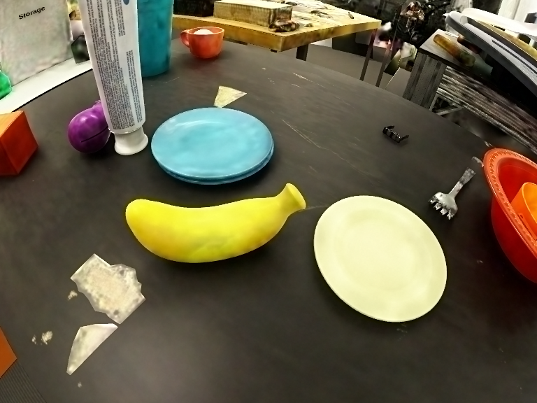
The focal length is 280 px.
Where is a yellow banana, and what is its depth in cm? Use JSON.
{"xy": [170, 226], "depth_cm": 13.3}
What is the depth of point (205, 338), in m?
0.128
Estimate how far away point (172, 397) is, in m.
0.105
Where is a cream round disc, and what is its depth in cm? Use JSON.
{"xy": [365, 238], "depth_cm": 17.9}
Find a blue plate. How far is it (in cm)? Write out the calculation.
Pixel: (193, 154)
Edges: (151, 143), (272, 143)
Size in the image = 272 − 151 = 121 px
Actual size ≈ 9.9 cm
Distance = focal length × actual size / size in the image = 280 × 9.9 / 121 = 22.9 cm
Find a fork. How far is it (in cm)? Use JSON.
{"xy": [441, 199], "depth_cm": 21.6}
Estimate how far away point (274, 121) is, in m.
0.272
